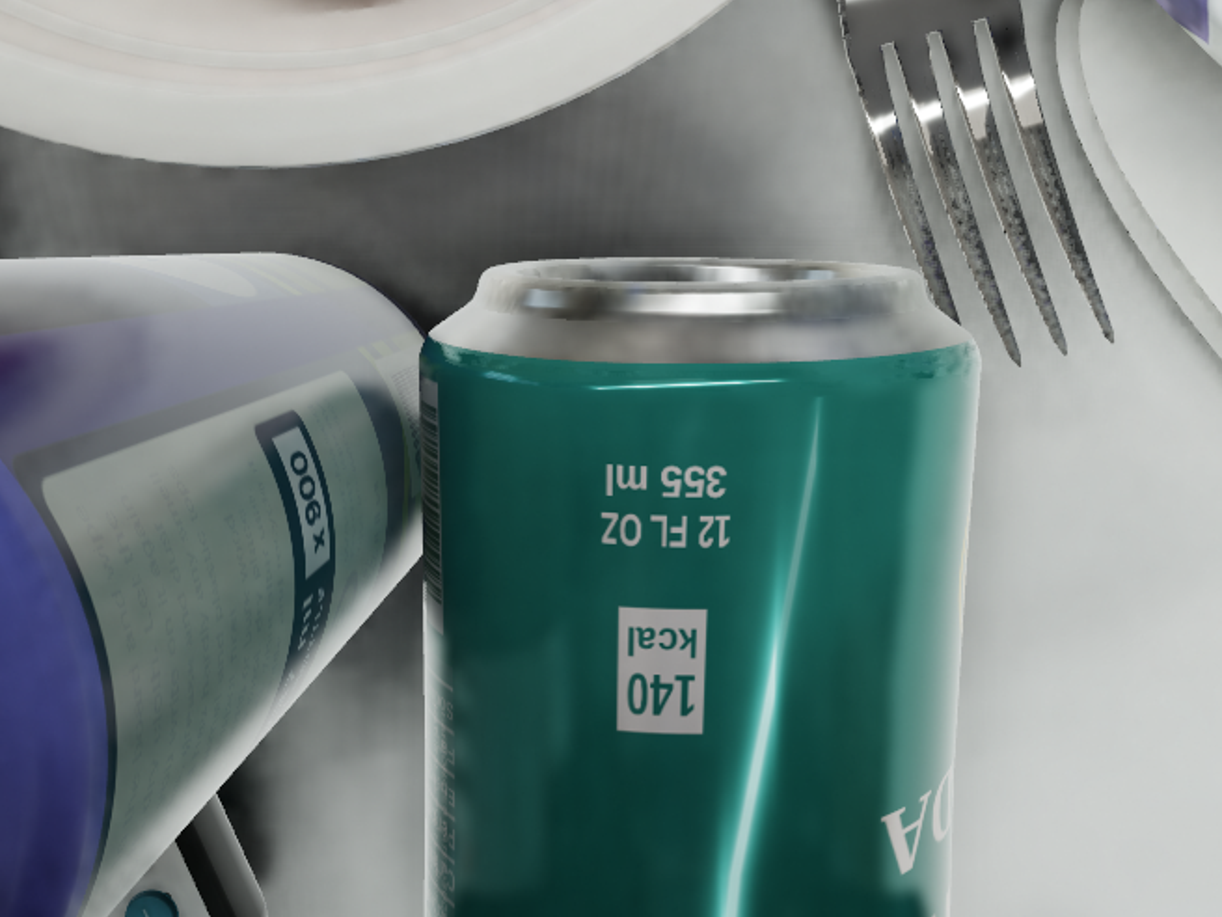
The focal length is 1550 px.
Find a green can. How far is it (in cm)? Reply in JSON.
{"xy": [762, 705], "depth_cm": 15.4}
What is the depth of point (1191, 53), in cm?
20.6
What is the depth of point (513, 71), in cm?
15.3
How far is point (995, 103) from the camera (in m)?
0.212
